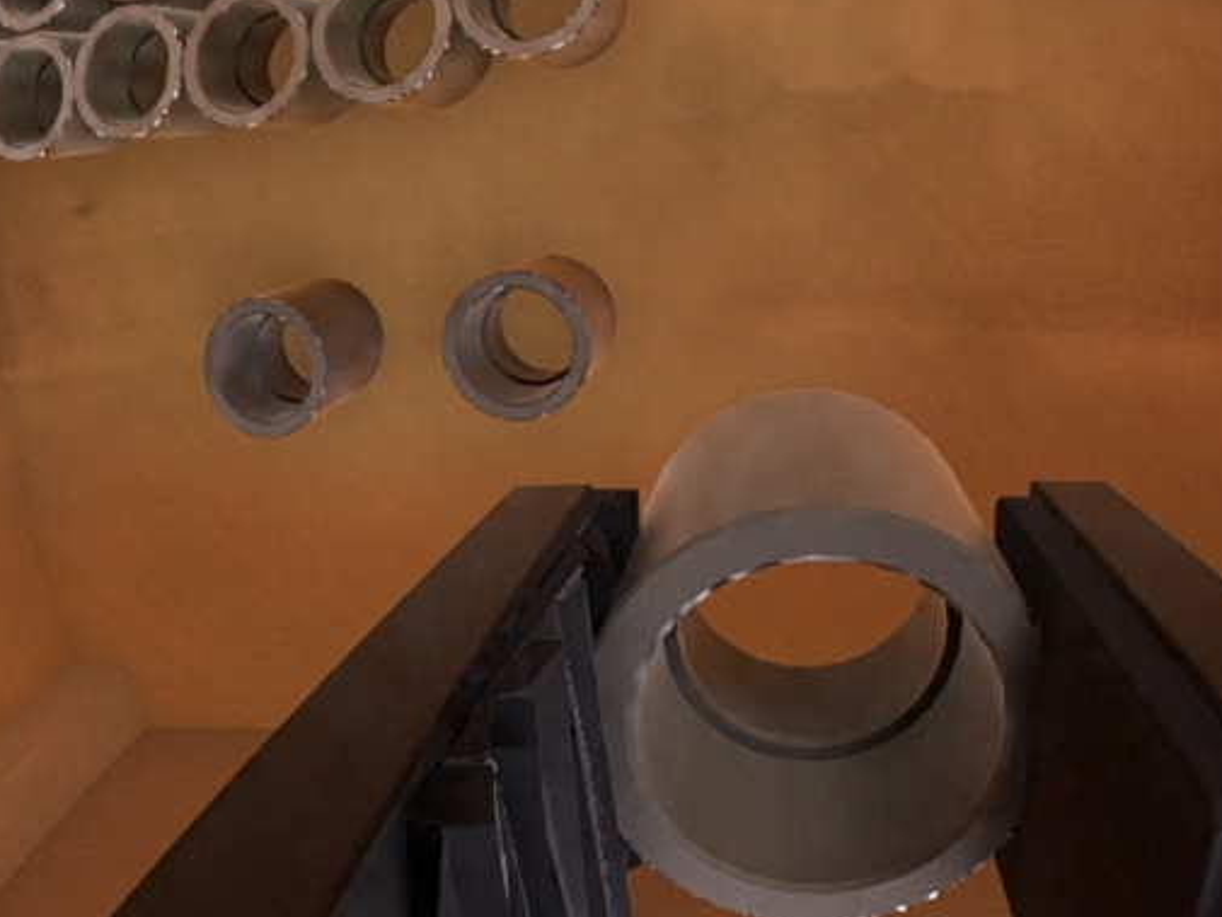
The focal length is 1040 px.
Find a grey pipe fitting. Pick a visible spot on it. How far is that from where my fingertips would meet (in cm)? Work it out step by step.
Where the fingertips would meet: at (812, 654), depth ≈ 8.4 cm
Grey pipe fitting: at (734, 782), depth ≈ 8.3 cm
Forward = object depth − fingertip depth = 8.3 − 8.4 = -0.1 cm
Right of the fingertips ≈ -0.6 cm
Down from the fingertips ≈ 1.0 cm
Distance = √(forward² + right² + down²) = √((-0.1)² + (-0.6)² + 1.0²) = 1.2 cm
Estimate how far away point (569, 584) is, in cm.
6.2
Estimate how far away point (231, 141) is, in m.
0.22
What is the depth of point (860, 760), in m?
0.09
